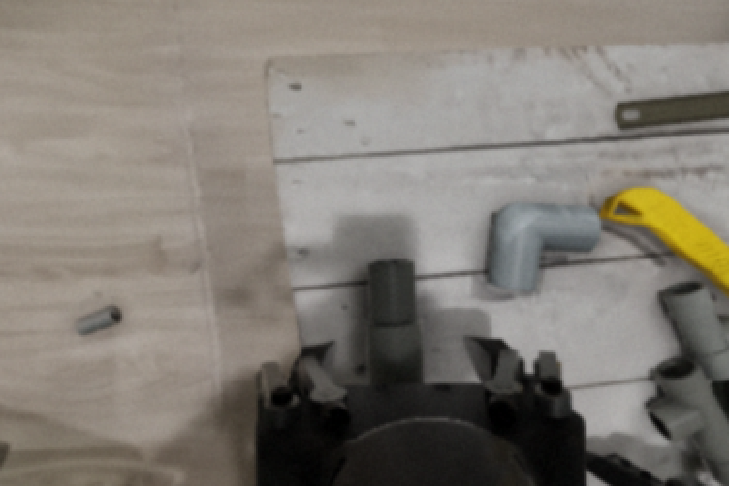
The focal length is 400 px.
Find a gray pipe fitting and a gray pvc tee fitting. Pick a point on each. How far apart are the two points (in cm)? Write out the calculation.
Gray pipe fitting: pixel (392, 308), depth ≈ 23.1 cm
Gray pvc tee fitting: pixel (675, 374), depth ≈ 26.0 cm
Gap in the image plane ≈ 19.1 cm
Depth gap = 26.0 - 23.1 = 2.9 cm
Straight-line distance = sqrt(gap in the image plane^2 + depth gap^2) = sqrt(19.1^2 + 2.9^2) = 19.3 cm
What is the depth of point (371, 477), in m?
0.07
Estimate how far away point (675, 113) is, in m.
0.26
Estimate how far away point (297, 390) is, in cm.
15.6
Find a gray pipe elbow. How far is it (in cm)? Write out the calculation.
Pixel: (512, 225)
Opposite edges: (490, 244), (591, 250)
Size in pixels = sqrt((591 - 490)^2 + (250 - 244)^2) = 101 px
Physical size ≈ 6.2 cm
Depth = focal length * physical size / size in pixels = 400 * 6.2 / 101 = 24.6 cm
